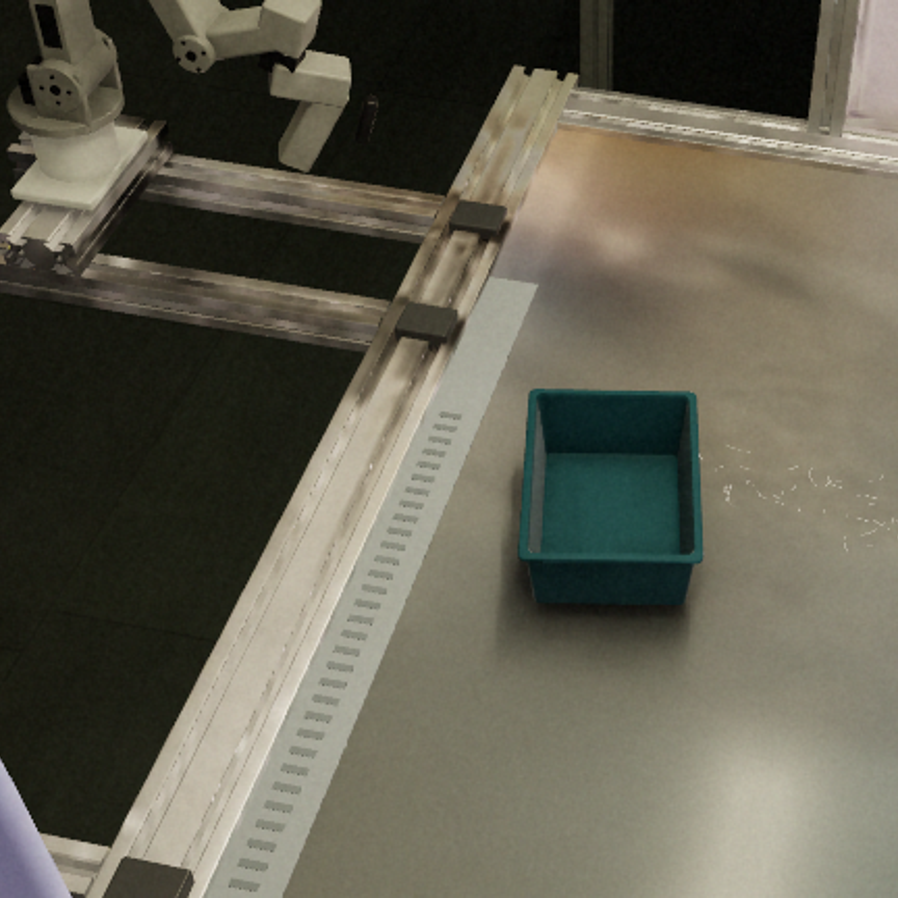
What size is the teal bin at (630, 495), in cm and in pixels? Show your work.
Actual size ~ 10.9 cm
Edges: (522, 495), (700, 498)
Size in the image = sqrt((700 - 522)**2 + (498 - 495)**2) = 178 px
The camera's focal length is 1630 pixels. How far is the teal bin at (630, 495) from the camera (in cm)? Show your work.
Depth = focal length * actual size / size in the image = 1630 * 10.9 / 178 = 99.8 cm
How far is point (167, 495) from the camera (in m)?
2.102
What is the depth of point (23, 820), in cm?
6.0
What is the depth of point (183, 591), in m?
1.989
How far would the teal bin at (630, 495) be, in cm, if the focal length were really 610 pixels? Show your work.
Depth = focal length * actual size / size in the image = 610 * 10.9 / 178 = 37.4 cm
